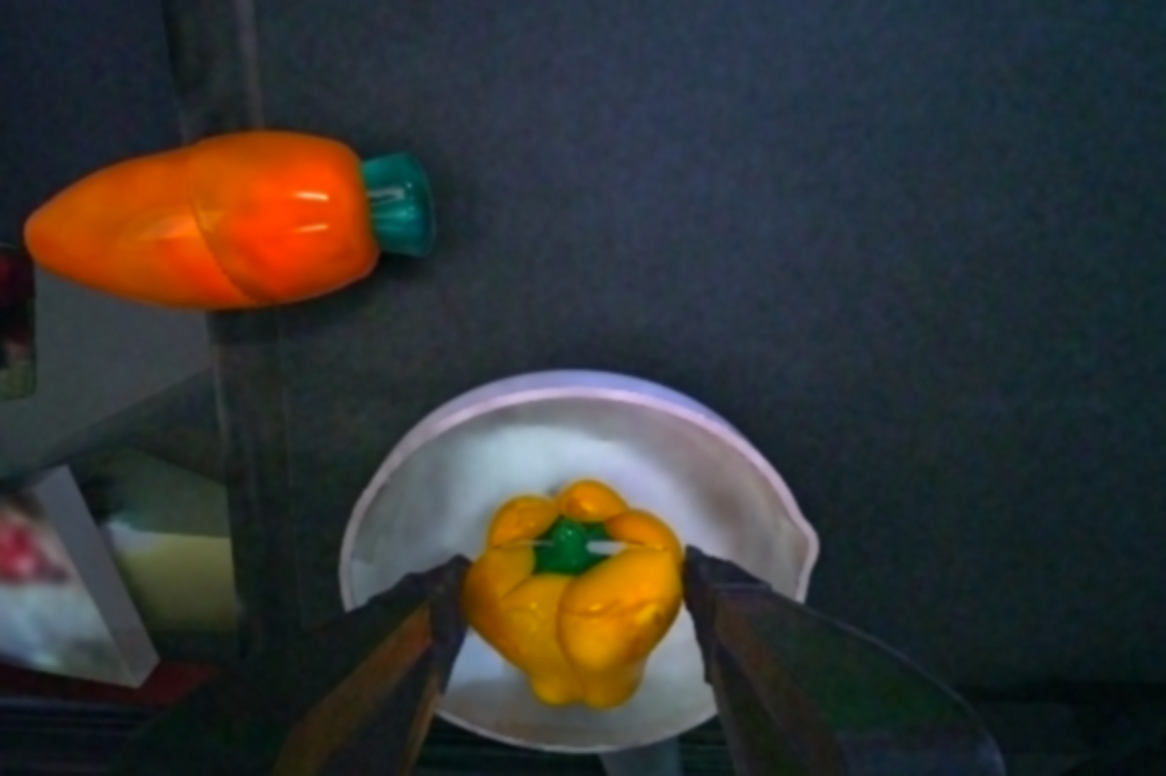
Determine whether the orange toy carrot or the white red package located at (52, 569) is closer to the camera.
The orange toy carrot

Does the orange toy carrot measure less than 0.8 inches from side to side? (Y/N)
N

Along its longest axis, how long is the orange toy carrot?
3.3 inches

